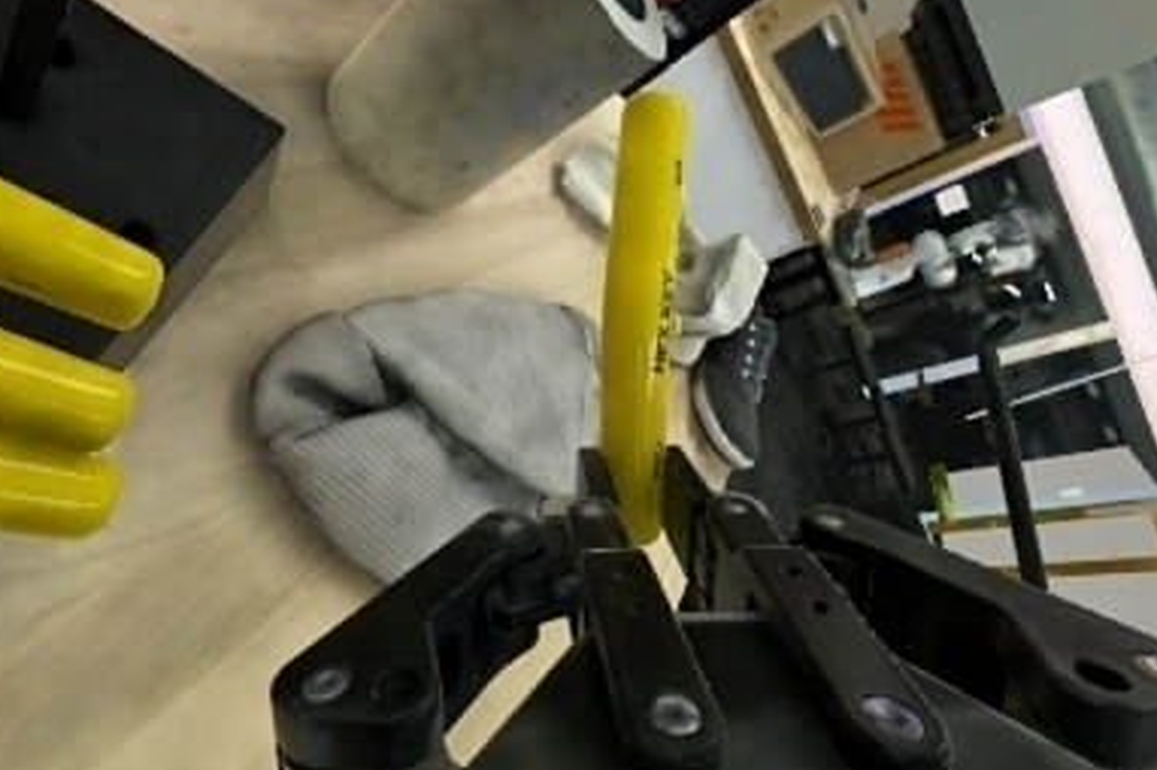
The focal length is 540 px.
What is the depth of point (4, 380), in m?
0.074
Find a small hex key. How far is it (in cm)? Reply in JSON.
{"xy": [49, 389], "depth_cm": 7.8}
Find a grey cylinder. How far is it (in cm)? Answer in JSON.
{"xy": [504, 50], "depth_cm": 23.3}
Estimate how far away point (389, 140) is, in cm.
27.9
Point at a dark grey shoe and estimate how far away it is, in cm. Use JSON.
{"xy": [746, 353], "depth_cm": 51.7}
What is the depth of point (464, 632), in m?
0.097
